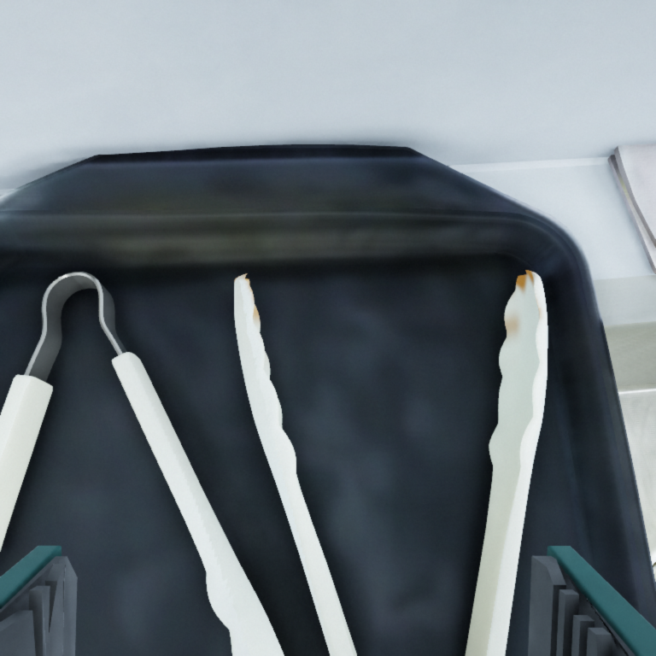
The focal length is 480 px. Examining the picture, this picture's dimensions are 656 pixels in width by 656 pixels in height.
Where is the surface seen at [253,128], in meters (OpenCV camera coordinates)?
(-0.033, -0.087, 0.208)

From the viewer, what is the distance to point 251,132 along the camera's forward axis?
211 millimetres

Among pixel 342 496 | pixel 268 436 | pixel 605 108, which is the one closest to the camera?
pixel 268 436

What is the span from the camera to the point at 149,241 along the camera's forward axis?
0.706 ft

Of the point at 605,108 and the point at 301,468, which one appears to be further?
the point at 605,108

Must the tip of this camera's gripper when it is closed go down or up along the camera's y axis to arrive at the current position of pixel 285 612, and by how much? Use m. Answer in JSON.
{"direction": "down", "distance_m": 0.056}

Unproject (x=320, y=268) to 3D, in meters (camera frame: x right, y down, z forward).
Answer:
(-0.003, -0.028, 0.224)

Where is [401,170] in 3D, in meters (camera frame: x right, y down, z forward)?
(0.034, -0.072, 0.218)

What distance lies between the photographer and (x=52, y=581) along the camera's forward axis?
7.6cm

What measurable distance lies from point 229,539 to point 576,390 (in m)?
0.154

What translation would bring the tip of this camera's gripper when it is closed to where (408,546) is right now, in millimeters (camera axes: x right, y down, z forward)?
(36, 35, 101)

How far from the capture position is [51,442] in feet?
0.639

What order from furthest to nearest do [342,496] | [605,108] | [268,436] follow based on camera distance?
[605,108] > [342,496] > [268,436]

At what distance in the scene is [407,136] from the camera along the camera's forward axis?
0.223 metres

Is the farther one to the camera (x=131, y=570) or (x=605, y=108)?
(x=605, y=108)

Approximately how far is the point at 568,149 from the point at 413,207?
9.8 centimetres

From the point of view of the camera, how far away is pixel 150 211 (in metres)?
0.206

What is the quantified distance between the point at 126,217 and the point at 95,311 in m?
0.044

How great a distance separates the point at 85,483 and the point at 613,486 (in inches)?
8.08

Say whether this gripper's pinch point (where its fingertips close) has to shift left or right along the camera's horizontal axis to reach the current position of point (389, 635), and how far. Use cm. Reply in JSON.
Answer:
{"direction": "right", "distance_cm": 2.7}

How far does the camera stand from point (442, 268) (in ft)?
0.742

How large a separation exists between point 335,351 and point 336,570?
87 mm

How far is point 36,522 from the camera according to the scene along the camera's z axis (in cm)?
18.5

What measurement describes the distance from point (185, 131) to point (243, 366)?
0.352 feet

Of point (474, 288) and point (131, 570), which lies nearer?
point (131, 570)

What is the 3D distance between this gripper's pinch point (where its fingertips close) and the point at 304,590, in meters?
0.108

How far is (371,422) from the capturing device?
0.202 metres
